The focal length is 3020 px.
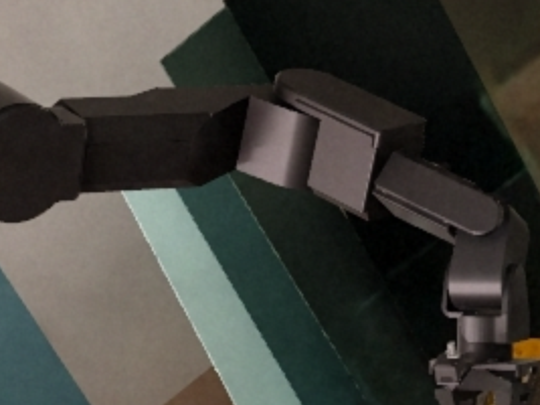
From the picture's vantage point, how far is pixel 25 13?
13.077ft

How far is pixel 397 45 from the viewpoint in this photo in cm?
368.1

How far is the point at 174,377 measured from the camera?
173.55 inches

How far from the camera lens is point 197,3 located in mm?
4140

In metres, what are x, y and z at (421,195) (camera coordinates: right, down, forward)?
(0.155, -0.007, 3.086)

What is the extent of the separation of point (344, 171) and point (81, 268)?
114.4cm

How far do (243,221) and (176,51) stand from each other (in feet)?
1.028

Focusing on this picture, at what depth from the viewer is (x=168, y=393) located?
4.415 metres

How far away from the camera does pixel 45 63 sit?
13.251 feet

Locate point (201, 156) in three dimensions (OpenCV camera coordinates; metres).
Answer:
(-0.071, -0.047, 3.127)

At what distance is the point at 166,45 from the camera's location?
414.1cm

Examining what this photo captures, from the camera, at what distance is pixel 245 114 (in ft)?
10.462

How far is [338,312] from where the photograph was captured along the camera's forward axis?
3.789m

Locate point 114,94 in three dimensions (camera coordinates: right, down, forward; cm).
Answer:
(-21.2, -14.7, 412.6)

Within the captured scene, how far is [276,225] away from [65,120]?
737 millimetres
